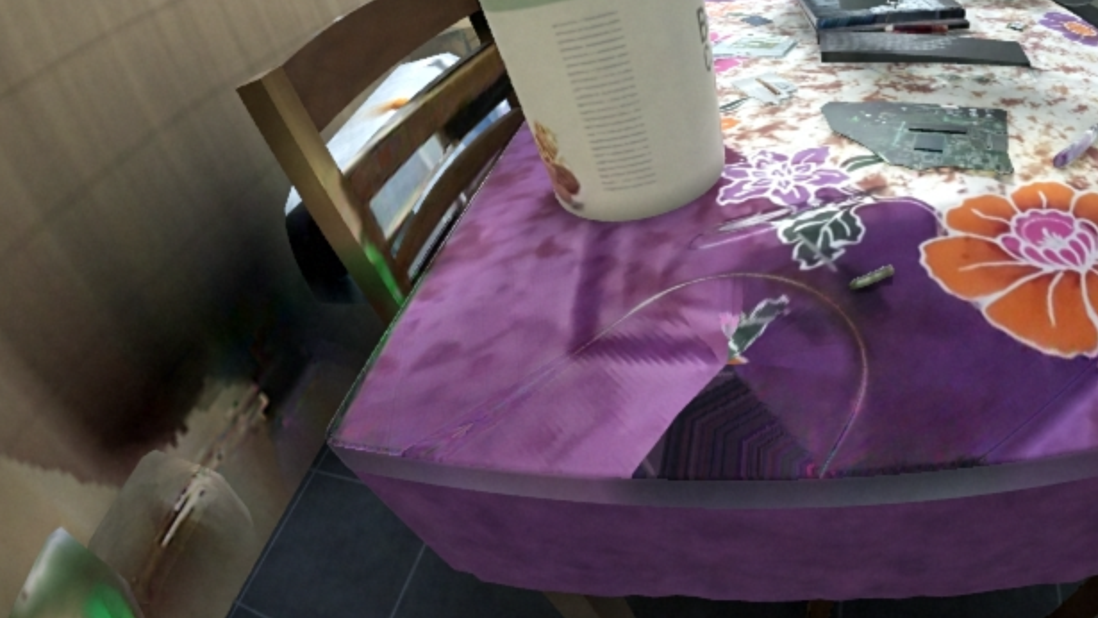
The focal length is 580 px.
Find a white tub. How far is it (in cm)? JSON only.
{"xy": [609, 63], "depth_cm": 37.2}
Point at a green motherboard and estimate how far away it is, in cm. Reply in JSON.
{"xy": [931, 133], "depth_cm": 41.9}
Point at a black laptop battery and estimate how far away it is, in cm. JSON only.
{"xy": [936, 47], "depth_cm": 54.1}
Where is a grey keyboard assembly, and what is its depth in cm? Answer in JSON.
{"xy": [945, 4], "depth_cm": 61.6}
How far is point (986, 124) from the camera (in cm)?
40.3
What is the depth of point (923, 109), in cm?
45.3
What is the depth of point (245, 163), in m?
1.27
